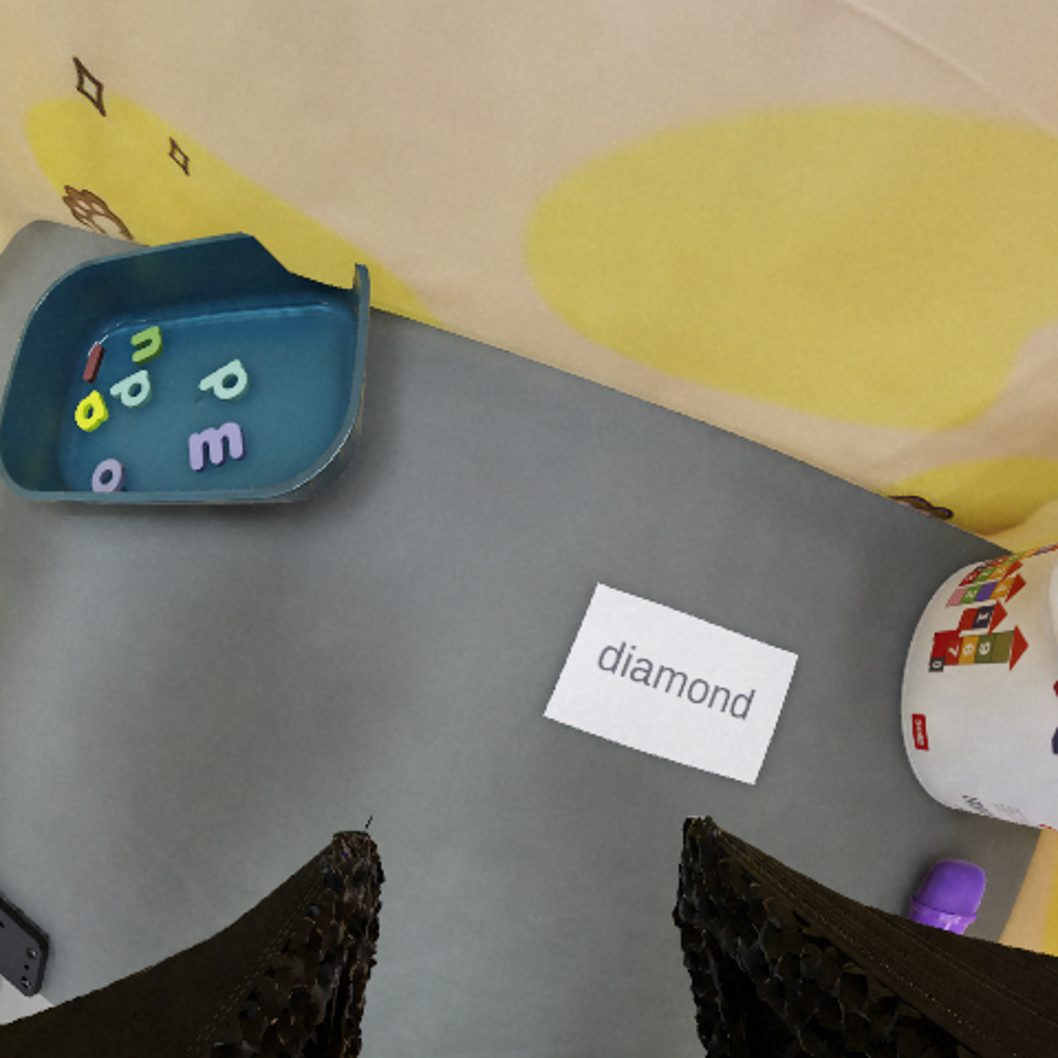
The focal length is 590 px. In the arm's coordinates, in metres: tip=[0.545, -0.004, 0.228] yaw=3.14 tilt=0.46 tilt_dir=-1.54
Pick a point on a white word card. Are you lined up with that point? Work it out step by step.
White word card: at (671, 708)
Spot straight below the gripper: (505, 708)
Offset right in the image: about 0.091 m
Offset up in the image: about -0.004 m
Image right, in the arm's axes = (cos(yaw), sin(yaw)) = (cos(3.14), sin(3.14)) = (-1.000, 0.002)
Image up, in the arm's axes = (-sin(yaw), cos(yaw)) = (-0.002, -1.000)
Move = offset right * image right + offset up * image up = 0.091 * (-1.000, 0.002) + (-0.004) * (-0.002, -1.000) = (-0.091, 0.004) m
Goal = tip + move = (0.545, -0.004) + (-0.091, 0.004) = (0.454, 0.000) m
Length of the move = sqrt((-0.091)^2 + 0.004^2) = 0.091 m
Lined up (within 0.02 m)? 0.091 >= 0.02, so no
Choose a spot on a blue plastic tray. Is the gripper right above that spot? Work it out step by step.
Blue plastic tray: at (294, 397)
Spot straight below the gripper: (505, 708)
Offset right in the image: about -0.131 m
Offset up in the image: about 0.182 m
Image right, in the arm's axes = (cos(yaw), sin(yaw)) = (cos(3.14), sin(3.14)) = (-1.000, 0.002)
Image up, in the arm's axes = (-sin(yaw), cos(yaw)) = (-0.002, -1.000)
Move = offset right * image right + offset up * image up = -0.131 * (-1.000, 0.002) + 0.182 * (-0.002, -1.000) = (0.131, -0.182) m
Goal = tip + move = (0.545, -0.004) + (0.131, -0.182) = (0.676, -0.186) m
Length of the move = sqrt(0.131^2 + (-0.182)^2) = 0.224 m
Lined up (within 0.02 m)? 0.224 >= 0.02, so no
